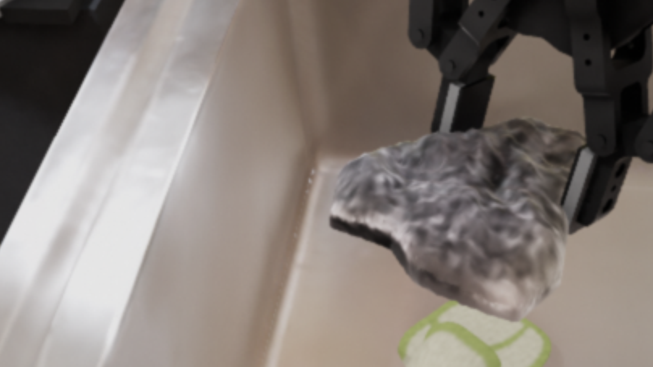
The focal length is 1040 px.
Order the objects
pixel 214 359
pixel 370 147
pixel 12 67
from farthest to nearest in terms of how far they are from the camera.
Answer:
pixel 370 147 → pixel 12 67 → pixel 214 359

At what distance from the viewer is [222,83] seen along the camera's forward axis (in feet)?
1.951

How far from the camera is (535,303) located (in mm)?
377

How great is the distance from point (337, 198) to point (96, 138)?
17.4 cm

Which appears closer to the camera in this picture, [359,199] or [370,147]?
[359,199]

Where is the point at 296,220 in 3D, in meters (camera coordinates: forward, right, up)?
(0.796, -0.023, -0.028)

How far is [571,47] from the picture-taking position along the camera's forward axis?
1.272 ft

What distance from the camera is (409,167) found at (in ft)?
1.400

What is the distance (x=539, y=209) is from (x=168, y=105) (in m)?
0.233

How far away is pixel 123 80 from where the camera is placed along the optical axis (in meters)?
0.562

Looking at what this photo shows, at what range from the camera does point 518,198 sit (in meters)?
0.404

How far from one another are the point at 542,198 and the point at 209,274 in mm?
240

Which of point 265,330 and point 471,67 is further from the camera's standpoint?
point 265,330

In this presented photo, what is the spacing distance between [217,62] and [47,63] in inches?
5.76

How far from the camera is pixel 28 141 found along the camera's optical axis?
0.723m

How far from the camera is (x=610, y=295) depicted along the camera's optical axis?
2.452 feet

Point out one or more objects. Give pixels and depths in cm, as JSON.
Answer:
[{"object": "green white scrap", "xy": [471, 358], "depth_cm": 68.0}]

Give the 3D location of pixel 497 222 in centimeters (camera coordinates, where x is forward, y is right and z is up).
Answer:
(38.8, 6.2, -1.4)
